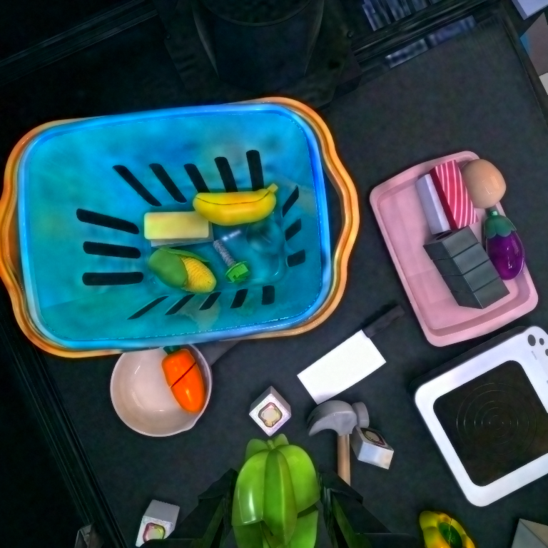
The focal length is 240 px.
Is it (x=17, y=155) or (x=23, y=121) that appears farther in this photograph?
(x=23, y=121)

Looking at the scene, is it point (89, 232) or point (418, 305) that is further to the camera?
point (418, 305)

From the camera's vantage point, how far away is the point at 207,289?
27.5cm

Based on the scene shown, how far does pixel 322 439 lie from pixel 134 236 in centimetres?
35.1

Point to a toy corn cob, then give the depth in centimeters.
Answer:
[174,277], 26.4 centimeters

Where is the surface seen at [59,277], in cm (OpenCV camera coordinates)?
(-18.4, 0.3, 20.6)

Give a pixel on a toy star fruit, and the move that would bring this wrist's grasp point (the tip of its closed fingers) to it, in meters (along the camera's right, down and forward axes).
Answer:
(283,477), offset (0.003, -0.022, -0.026)

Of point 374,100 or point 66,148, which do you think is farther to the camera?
point 374,100

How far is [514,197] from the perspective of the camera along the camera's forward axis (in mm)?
315

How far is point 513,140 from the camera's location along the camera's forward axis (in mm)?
316

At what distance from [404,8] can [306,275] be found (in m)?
0.40

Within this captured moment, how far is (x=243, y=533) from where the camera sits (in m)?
0.13

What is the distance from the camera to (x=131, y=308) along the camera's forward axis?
0.838ft

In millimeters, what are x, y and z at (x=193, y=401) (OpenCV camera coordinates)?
(-92, 146, 276)

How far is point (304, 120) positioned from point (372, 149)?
16.8 cm

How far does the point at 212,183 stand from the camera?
0.893ft

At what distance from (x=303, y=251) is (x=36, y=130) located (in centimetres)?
27.3

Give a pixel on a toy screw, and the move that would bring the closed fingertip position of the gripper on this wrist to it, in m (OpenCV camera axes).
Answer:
(233, 273), offset (-0.050, -0.126, 0.134)

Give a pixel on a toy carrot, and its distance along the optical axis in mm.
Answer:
(170, 367), 273 mm

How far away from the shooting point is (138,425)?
28.4 cm

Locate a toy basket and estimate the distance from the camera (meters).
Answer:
(32,190), 0.192 meters

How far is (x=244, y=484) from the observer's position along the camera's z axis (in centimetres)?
12.8
